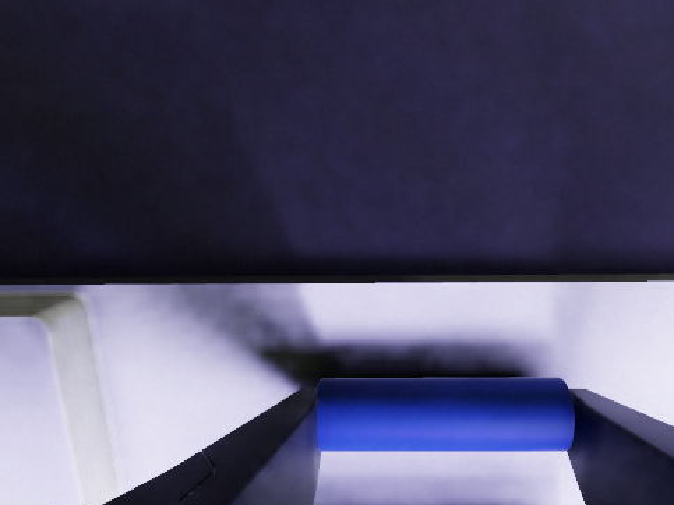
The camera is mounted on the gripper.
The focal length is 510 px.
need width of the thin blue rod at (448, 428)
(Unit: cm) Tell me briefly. 1.4 cm
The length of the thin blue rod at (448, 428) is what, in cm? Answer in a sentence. It comes to about 4.9 cm.
